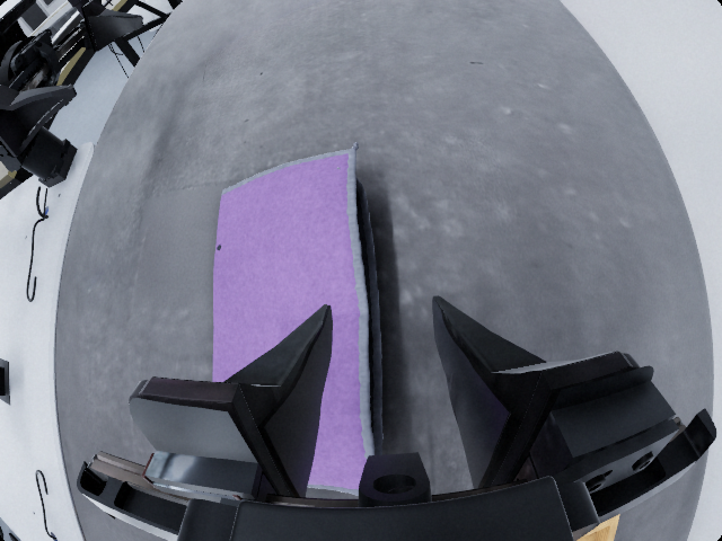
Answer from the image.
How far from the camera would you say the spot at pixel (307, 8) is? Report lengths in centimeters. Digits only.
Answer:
31.4
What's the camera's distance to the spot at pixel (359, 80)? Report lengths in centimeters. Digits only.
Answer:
26.2
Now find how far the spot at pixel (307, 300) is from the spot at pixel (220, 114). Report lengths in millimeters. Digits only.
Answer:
229
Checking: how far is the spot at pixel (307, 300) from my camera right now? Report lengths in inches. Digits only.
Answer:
7.1
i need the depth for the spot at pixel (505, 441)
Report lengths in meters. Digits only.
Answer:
0.062
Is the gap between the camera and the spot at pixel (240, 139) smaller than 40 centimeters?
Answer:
Yes
